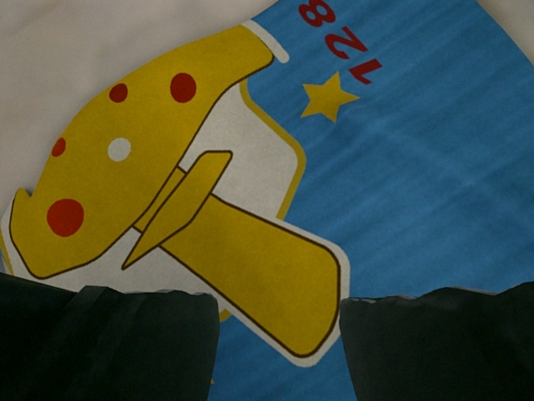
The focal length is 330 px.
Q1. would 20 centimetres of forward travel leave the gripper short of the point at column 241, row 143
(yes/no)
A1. no

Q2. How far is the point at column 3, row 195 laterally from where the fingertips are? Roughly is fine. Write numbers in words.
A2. left by seventeen centimetres

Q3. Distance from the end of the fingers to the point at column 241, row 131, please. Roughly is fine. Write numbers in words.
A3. eleven centimetres

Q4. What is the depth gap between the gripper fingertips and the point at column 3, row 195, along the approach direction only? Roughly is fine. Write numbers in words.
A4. twelve centimetres

